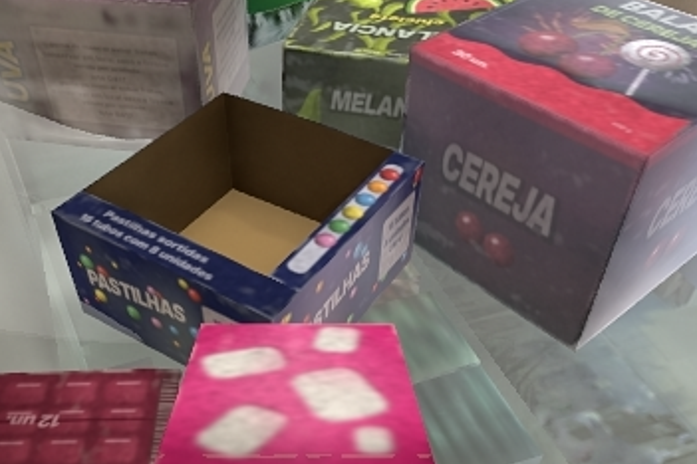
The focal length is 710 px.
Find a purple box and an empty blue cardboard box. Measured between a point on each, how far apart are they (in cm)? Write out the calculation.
Purple box: at (179, 38), depth ≈ 38.4 cm
Empty blue cardboard box: at (207, 197), depth ≈ 39.8 cm
Offset in the image plane ≈ 8.4 cm
Depth offset = 39.8 - 38.4 = 1.4 cm
Total distance = √(offset in the image plane² + depth offset²) = √(8.4² + 1.4²) = 8.5 cm
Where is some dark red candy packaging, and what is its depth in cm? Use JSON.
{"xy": [90, 431], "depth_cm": 27.0}
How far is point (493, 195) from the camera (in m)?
0.318
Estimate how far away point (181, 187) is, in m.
0.374
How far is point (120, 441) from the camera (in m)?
0.267
